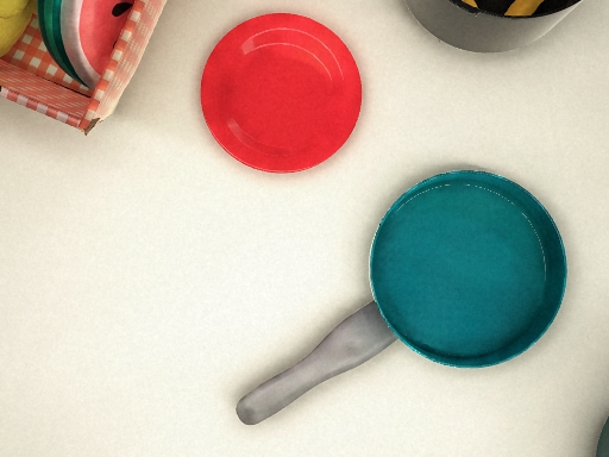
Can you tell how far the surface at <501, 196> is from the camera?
51.3 cm.

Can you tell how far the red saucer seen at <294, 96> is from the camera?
51.3 cm.

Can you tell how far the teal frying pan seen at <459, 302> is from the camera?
50.9 cm.

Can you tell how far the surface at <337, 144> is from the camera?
50.7 cm.

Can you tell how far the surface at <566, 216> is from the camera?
51.5 cm.

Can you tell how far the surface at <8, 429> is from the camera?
50.2 cm.

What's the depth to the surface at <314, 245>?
51.1 cm.

